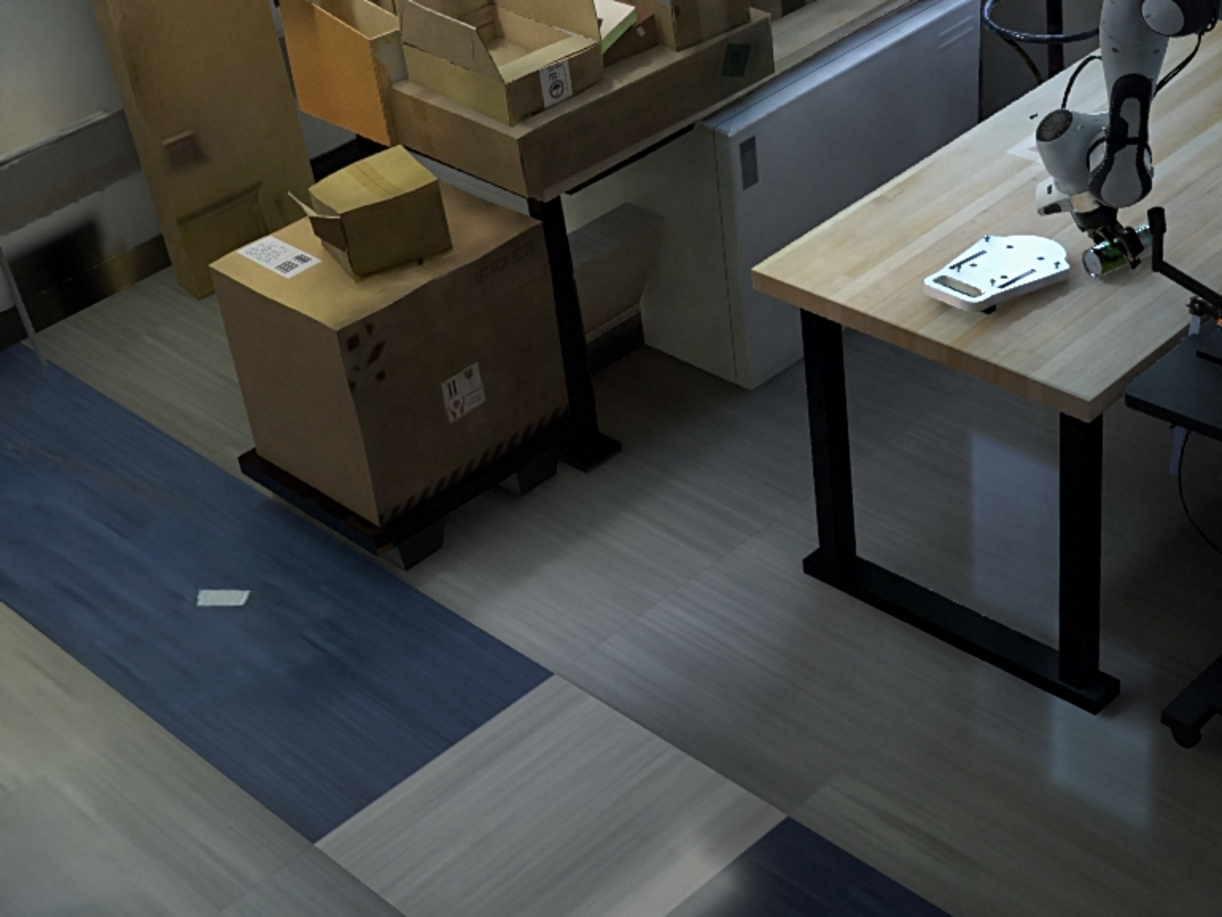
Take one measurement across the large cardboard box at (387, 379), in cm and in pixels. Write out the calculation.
Physical span ≈ 69.0 cm
Endpoints: (243, 401), (561, 354)
Apparent span = √((561 - 243)² + (401 - 354)²) = 321 px
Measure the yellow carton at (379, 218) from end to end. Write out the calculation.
Physical span ≈ 25.6 cm
Endpoints: (321, 242), (440, 194)
Apparent span = √((440 - 321)² + (242 - 194)²) = 128 px
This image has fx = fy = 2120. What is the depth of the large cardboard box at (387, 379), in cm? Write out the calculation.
Depth = focal length × physical span / apparent span = 2120 × 69.0 / 321 = 455.7 cm
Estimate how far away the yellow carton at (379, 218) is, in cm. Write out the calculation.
Depth = focal length × physical span / apparent span = 2120 × 25.6 / 128 = 424.0 cm
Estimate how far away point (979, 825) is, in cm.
370.1
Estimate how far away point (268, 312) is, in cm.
431.2
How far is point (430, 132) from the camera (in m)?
4.410
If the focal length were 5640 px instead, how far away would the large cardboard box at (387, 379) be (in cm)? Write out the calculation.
Depth = focal length × physical span / apparent span = 5640 × 69.0 / 321 = 1212.3 cm
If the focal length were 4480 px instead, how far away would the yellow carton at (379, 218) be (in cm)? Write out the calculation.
Depth = focal length × physical span / apparent span = 4480 × 25.6 / 128 = 896.0 cm
